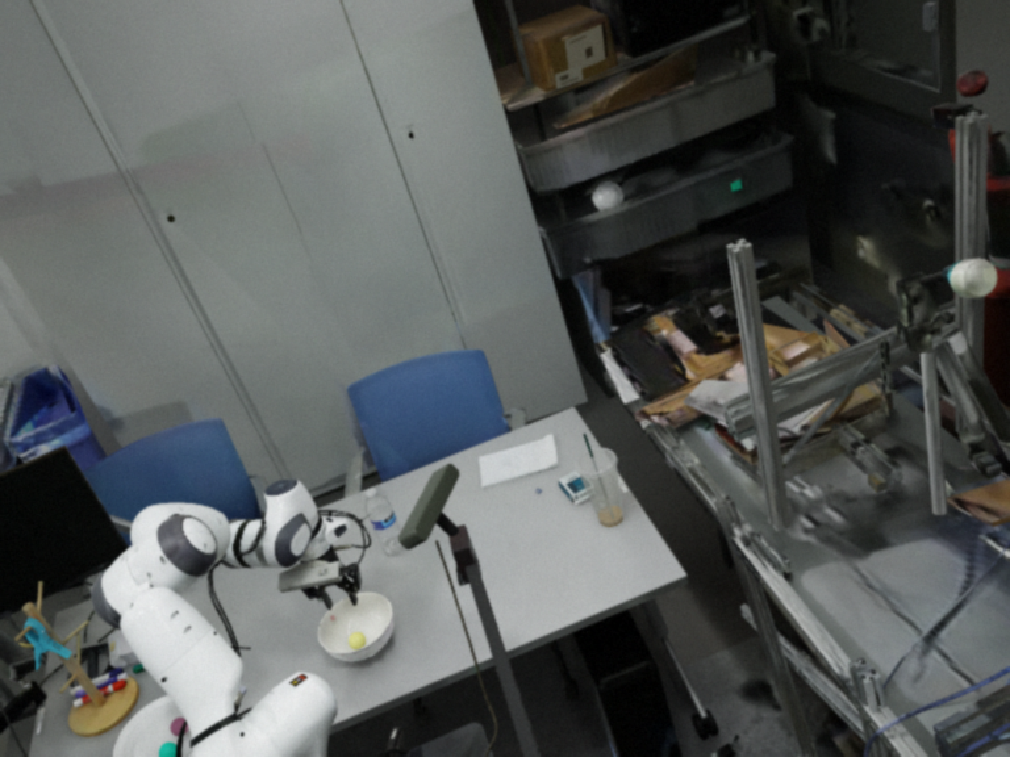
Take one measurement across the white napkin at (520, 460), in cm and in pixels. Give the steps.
Physical span ≈ 21.3 cm
Opposite edges: (481, 473), (556, 450)
Apparent span = √((556 - 481)² + (473 - 450)²) = 78 px
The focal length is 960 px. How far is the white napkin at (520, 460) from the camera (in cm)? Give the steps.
Depth = focal length × physical span / apparent span = 960 × 21.3 / 78 = 262.2 cm
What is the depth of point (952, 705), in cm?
171.9
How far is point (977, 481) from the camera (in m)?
2.123
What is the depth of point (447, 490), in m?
1.542
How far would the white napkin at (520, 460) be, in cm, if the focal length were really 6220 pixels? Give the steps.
Depth = focal length × physical span / apparent span = 6220 × 21.3 / 78 = 1698.5 cm
